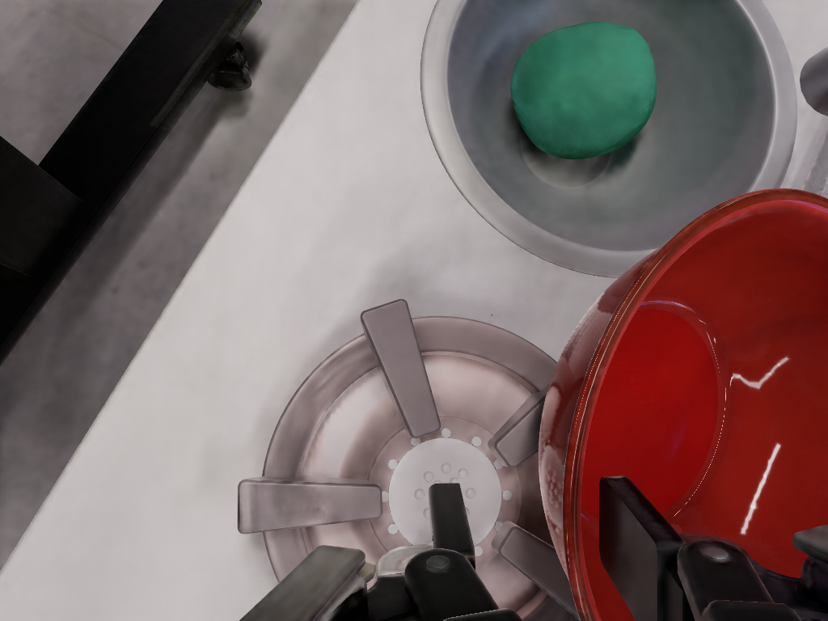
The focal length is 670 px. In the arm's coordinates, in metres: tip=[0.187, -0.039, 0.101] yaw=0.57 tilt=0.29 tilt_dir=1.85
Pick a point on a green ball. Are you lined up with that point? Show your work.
Green ball: pixel (581, 95)
Going straight down, the gripper lands at: (469, 481)
Offset right in the image ≈ 0.060 m
Offset up in the image ≈ 0.158 m
Image right, in the arm's axes = (cos(yaw), sin(yaw)) = (cos(0.57), sin(0.57)) = (0.842, 0.540)
Image up, in the arm's axes = (-sin(yaw), cos(yaw)) = (-0.540, 0.842)
Move = offset right × image right + offset up × image up = 0.060 × (0.842, 0.540) + 0.158 × (-0.540, 0.842) = (-0.035, 0.165) m
New position = tip + move = (0.187, -0.039) + (-0.035, 0.165) = (0.152, 0.126) m
Distance to move = √((-0.035)² + 0.165²) = 0.169 m
Lined up (within 0.02 m)? 0.169 ≥ 0.02, so no
